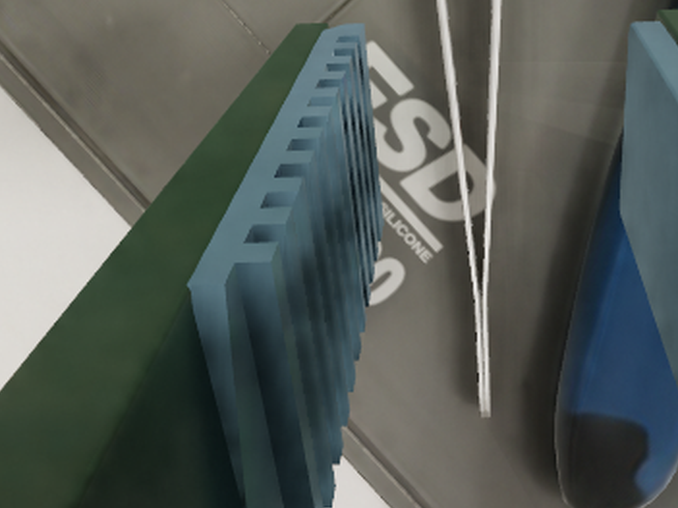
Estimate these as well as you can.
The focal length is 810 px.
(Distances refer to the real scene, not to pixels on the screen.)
Based on this photo, what's the distance between the point at 201,292 and the point at 516,364?

4.6 inches

How far from the camera would you say the point at 107,26 is?

6.1 inches

By what amount is the point at 387,138 deeper than the point at 201,292?

4.1 inches

What's the 3D distance the point at 408,194 to the point at 512,84?

1.1 inches

Work out how far the point at 107,26 is from the point at 387,138.

2.2 inches

Is the point at 516,364 less than 3 inches out from the lens? Write 1 for yes and 0 for no.

0

The point at 60,140 — depth?

6.1 inches

camera to the point at 408,194 distance pls

5.9 inches

